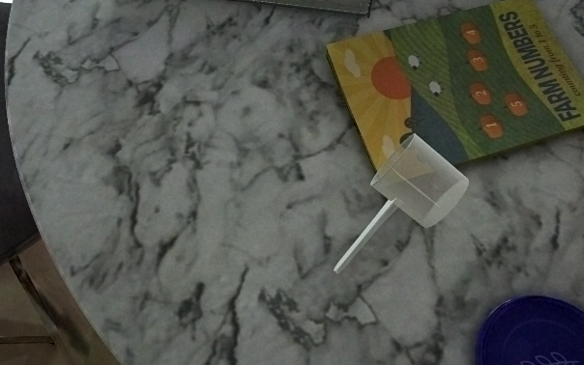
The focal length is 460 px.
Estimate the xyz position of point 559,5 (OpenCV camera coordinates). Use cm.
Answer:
(24.3, -16.1, 41.6)

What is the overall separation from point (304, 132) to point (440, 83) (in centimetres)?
11.8

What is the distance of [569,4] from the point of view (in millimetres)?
416

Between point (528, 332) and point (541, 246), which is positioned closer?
point (528, 332)

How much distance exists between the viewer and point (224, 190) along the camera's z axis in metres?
0.343

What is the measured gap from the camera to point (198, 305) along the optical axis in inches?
12.07

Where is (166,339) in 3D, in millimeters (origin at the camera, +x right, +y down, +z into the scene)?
(-82, 103, 298)

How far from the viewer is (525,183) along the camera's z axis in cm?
33.9

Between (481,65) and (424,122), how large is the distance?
0.244 feet

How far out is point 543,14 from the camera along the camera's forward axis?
412 mm

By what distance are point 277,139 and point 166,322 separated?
0.158 meters

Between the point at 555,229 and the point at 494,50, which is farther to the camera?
the point at 494,50

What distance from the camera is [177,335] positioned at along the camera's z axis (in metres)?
0.298

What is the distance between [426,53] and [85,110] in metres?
0.286

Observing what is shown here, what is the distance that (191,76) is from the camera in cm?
39.1

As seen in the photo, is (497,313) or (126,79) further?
(126,79)

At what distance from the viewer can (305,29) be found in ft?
1.347
